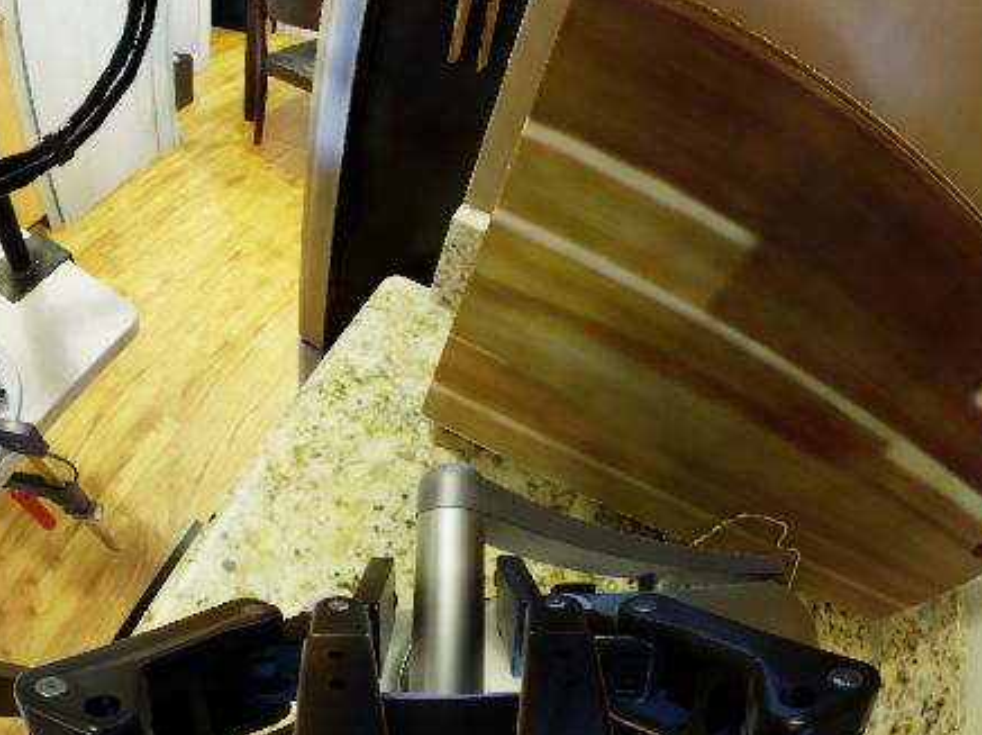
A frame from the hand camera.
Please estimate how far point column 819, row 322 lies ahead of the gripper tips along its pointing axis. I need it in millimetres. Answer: 44 mm or so.
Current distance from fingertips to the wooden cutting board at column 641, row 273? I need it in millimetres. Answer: 160 mm, roughly.
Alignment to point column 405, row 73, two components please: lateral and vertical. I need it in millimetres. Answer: Translate 29 mm to the left and 307 mm up.
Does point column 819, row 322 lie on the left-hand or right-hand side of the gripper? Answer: Pretty sure it's right.
